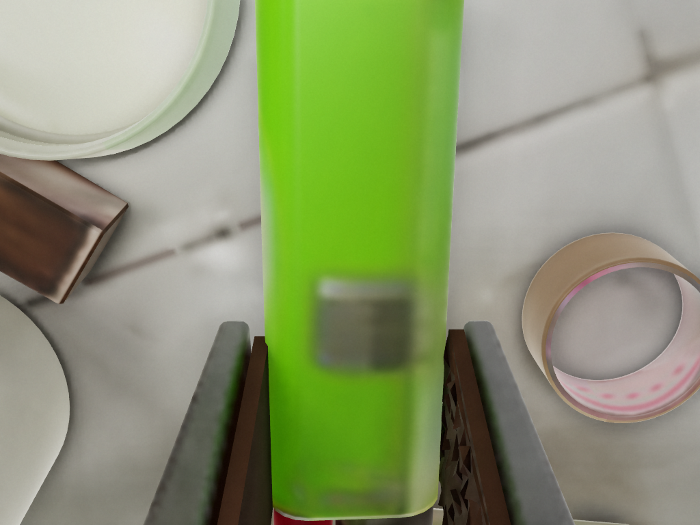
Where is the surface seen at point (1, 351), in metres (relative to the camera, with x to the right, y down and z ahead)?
(-0.059, 0.015, 0.141)

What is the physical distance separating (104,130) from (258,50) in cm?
5.9

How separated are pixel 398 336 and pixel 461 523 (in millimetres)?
24

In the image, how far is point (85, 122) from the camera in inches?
5.78

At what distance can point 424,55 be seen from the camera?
94 millimetres

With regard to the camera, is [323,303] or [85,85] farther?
[85,85]

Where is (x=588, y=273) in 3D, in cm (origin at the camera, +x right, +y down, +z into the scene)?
(4.0, 0.2, 13.9)

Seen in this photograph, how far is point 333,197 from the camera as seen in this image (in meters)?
0.10

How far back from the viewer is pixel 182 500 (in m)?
0.08

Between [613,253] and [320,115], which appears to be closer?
[320,115]

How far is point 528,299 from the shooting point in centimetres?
15.4

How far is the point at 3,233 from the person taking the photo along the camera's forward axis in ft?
0.45

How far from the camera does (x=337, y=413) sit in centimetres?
10.7

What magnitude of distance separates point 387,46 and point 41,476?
3.98 inches

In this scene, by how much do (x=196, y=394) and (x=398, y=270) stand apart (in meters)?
0.03

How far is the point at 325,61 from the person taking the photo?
0.311 feet
